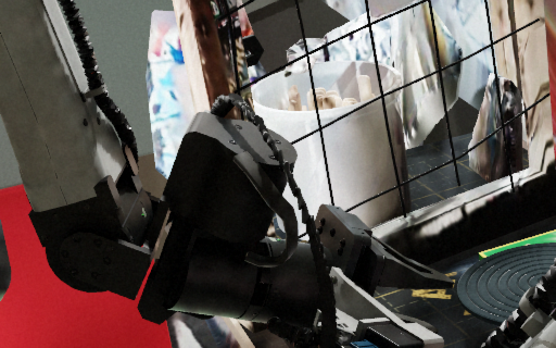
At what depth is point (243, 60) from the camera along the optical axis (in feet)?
3.429

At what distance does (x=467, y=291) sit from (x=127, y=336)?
172.2cm

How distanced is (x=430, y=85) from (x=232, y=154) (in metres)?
0.607

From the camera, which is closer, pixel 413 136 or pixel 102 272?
pixel 102 272

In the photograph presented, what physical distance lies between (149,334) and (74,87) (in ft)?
6.074

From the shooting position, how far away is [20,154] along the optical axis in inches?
35.91

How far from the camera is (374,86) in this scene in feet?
4.265

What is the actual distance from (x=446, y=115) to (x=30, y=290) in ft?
5.306

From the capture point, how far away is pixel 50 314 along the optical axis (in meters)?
2.654

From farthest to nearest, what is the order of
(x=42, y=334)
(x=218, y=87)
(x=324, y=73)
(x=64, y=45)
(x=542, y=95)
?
(x=42, y=334), (x=324, y=73), (x=542, y=95), (x=218, y=87), (x=64, y=45)

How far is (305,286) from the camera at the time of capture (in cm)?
95.6

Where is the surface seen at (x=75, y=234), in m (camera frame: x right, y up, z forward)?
(-0.127, -0.038, 0.914)

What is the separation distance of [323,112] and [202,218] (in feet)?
0.988

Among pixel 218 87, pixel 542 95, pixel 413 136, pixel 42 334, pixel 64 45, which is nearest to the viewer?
pixel 64 45

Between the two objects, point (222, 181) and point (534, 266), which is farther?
point (534, 266)

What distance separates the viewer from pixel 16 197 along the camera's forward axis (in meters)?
2.565

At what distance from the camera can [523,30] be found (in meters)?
1.177

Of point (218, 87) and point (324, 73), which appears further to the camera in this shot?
point (324, 73)

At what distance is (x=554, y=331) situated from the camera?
0.458 meters

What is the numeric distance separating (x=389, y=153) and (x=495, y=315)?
25.9 cm

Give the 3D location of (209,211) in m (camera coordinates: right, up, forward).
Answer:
(-0.043, -0.023, 0.913)

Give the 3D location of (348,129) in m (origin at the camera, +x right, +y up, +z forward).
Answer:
(0.058, 0.036, 1.206)

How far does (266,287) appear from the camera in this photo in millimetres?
953
